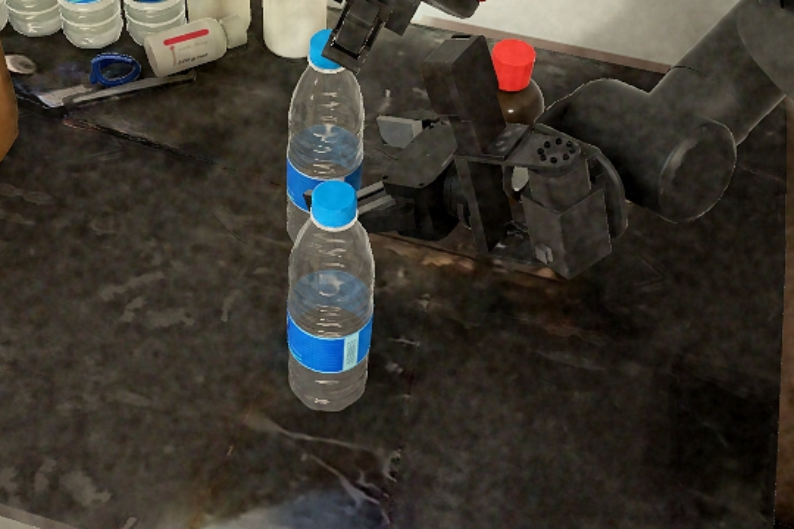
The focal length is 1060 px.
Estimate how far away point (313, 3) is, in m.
1.07
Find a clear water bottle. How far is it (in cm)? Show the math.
Location: (315, 326)
Edges: (286, 308), (373, 311)
Span in pixels = sqrt((373 - 286)**2 + (311 - 308)**2) = 87 px
Physical span ~ 6.3 cm
Depth = focal length * physical span / span in pixels = 1060 * 6.3 / 87 = 76.8 cm
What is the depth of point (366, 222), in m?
0.81
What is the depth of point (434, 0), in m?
0.41
